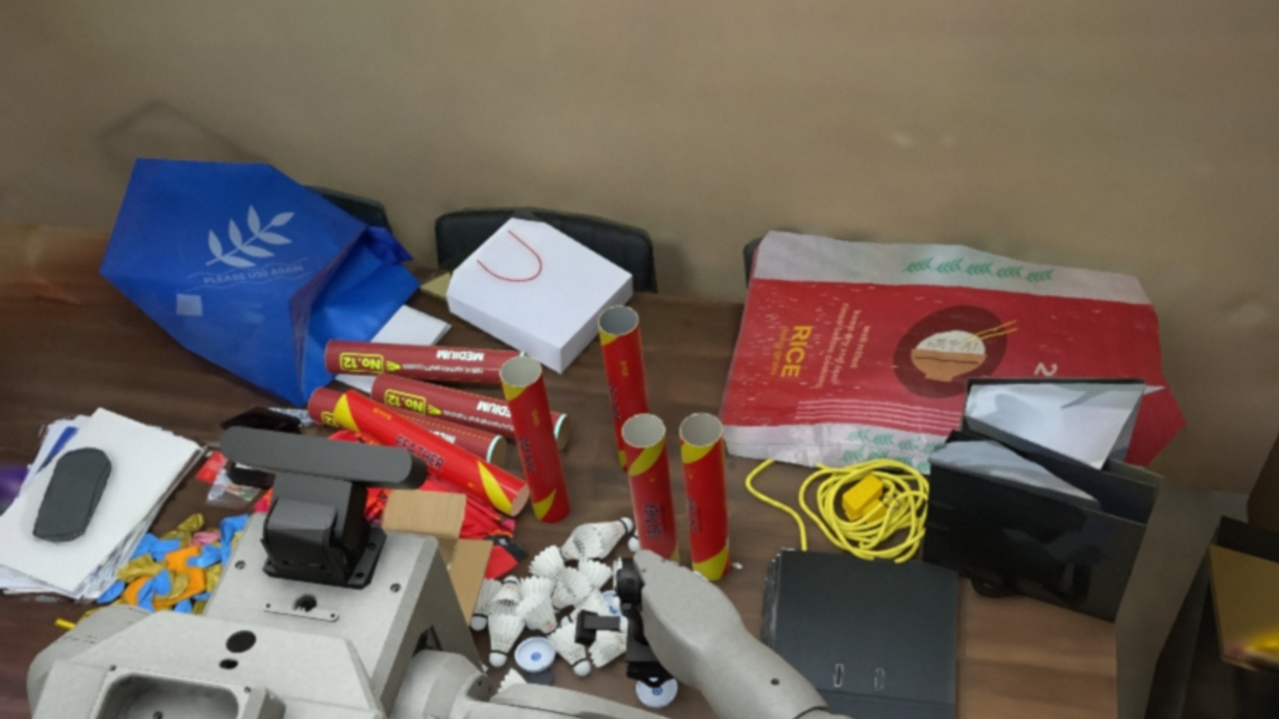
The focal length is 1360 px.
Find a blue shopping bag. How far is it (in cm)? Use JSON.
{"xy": [223, 293], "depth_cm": 220.9}
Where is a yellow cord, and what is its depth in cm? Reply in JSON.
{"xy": [871, 490], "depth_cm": 215.0}
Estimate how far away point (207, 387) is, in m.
2.37
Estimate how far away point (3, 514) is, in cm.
216.5
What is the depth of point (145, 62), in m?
2.66
